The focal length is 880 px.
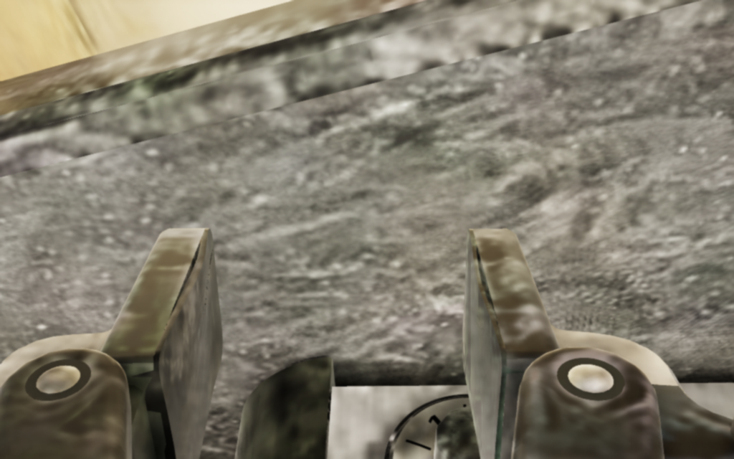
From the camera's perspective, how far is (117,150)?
24.2cm

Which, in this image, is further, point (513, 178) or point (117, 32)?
point (117, 32)

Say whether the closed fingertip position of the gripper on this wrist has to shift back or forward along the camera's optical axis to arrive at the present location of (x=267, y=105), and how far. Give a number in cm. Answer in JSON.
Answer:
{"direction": "forward", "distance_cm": 10.1}

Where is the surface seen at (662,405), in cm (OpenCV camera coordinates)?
(3.0, 1.8, 8.9)

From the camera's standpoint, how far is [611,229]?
25.5 centimetres

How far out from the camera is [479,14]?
0.716 ft

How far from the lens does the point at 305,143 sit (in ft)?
0.78

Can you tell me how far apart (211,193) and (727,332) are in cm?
16.8

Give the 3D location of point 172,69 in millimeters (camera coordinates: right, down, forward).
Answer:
(-53, -43, 239)

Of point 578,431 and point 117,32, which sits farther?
point 117,32

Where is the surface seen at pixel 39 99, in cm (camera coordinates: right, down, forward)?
(-9.3, -3.7, 25.1)

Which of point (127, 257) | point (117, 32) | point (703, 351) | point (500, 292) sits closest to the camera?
point (500, 292)

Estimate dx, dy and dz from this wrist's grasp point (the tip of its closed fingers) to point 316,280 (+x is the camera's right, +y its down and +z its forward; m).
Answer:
(-0.012, 0.008, 0.140)

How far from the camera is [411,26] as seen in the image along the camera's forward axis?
0.22m

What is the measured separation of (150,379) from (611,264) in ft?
0.65

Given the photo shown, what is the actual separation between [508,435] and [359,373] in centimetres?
20.5

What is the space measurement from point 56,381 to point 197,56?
0.561 ft

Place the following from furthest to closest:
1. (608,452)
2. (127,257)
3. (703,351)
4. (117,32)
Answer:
1. (117,32)
2. (703,351)
3. (127,257)
4. (608,452)

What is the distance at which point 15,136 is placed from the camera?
24.4 centimetres

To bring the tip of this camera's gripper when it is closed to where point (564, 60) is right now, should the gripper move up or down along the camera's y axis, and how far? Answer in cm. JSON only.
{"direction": "up", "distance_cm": 5.0}

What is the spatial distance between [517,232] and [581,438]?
0.18m

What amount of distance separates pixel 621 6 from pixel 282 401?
0.16 metres

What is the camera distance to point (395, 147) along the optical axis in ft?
0.78

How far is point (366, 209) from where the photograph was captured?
0.829 feet

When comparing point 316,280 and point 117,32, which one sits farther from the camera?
point 117,32

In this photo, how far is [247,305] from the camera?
10.95 inches

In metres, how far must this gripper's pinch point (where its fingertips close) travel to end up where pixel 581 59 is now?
0.12
